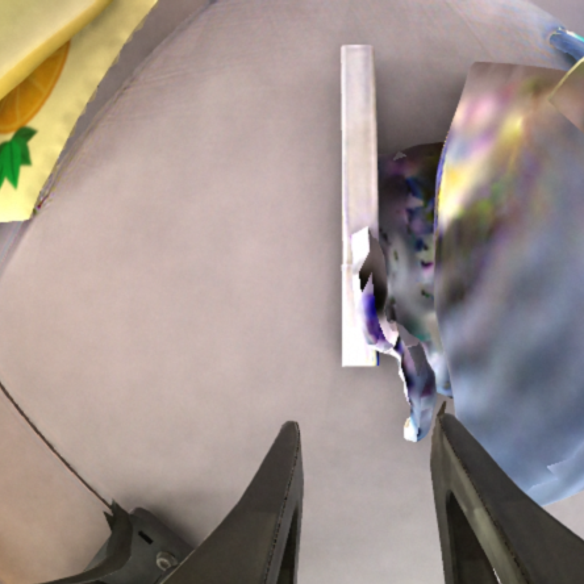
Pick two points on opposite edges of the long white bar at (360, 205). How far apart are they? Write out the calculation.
Real size ≈ 1.6 cm
Edge pixels: (342, 205), (377, 205)
Size in pixels = 377 - 342 = 35 px
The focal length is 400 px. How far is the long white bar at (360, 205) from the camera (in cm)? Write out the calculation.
Distance from the camera = focal length · real size / size in pixels = 400 · 1.6 / 35 = 18.3 cm
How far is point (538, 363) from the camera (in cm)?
10.8
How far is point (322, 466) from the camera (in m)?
0.20
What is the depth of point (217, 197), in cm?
20.0
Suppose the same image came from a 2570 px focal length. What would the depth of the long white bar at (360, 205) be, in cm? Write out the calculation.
Distance from the camera = focal length · real size / size in pixels = 2570 · 1.6 / 35 = 117.5 cm
